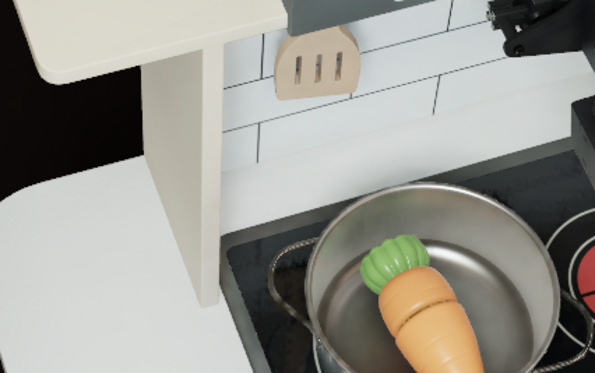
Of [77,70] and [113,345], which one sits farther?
[113,345]

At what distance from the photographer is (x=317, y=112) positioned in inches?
41.85

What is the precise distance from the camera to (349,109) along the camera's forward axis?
1.071 meters

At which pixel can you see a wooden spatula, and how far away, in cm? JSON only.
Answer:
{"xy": [299, 90], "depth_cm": 99.4}

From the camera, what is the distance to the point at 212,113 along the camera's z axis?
2.931 ft

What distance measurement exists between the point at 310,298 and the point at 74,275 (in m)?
0.134

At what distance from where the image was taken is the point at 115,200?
3.502 ft

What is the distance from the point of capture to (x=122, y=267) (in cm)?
104.7

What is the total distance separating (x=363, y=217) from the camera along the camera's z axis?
101.7 centimetres

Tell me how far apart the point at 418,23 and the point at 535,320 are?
0.514 ft

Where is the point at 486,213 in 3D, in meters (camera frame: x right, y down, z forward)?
(0.092, 0.013, 1.017)

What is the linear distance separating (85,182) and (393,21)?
7.14 inches

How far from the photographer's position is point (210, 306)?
1037 mm

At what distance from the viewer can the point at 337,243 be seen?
3.327ft

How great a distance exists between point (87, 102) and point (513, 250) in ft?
2.619

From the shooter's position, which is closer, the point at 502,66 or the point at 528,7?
the point at 528,7

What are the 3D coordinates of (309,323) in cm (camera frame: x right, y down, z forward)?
(0.6, 6.4, 98.4)
